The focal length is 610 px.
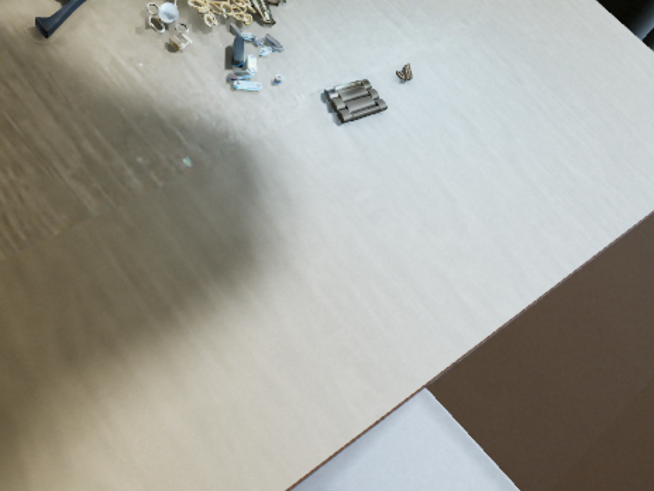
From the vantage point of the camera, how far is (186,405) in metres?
0.173

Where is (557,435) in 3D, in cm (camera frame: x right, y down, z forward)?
(28.0, 23.2, 75.1)

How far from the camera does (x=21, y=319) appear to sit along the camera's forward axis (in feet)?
0.560

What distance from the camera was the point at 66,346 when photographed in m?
0.171

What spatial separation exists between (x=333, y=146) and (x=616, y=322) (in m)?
0.781

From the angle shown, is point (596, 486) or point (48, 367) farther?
point (596, 486)

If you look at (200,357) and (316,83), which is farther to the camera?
(316,83)

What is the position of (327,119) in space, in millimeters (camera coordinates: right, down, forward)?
(0, -54, 265)

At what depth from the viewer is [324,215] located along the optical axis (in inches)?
9.19

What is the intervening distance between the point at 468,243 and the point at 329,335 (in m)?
0.080

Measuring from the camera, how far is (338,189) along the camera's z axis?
0.799 feet

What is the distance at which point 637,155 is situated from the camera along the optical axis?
0.335 m

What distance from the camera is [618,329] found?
0.894 metres

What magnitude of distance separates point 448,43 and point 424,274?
0.157 meters

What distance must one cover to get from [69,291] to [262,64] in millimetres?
138

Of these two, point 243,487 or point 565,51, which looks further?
point 565,51

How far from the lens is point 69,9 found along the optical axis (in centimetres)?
24.2
